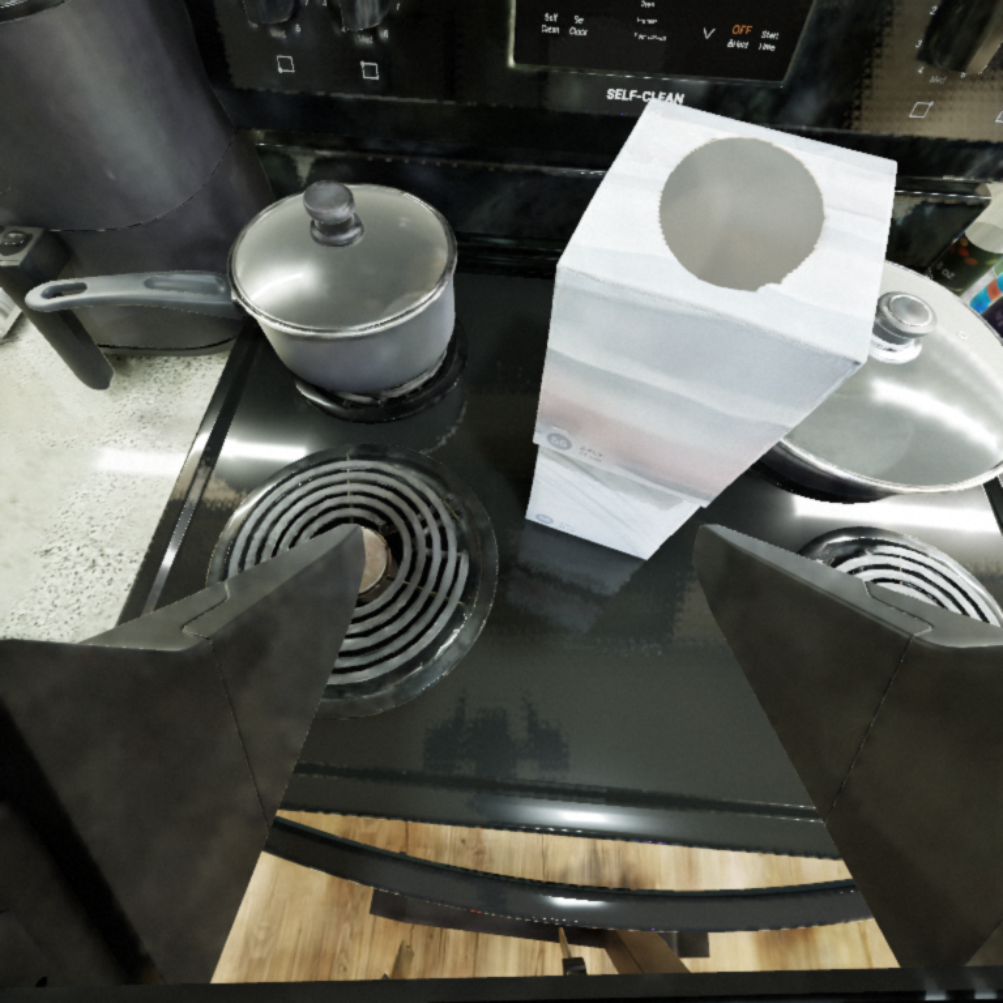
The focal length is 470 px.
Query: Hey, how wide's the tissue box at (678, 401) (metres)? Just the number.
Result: 0.111
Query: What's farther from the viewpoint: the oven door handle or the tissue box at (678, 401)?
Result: oven door handle
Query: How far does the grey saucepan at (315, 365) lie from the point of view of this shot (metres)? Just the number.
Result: 0.406
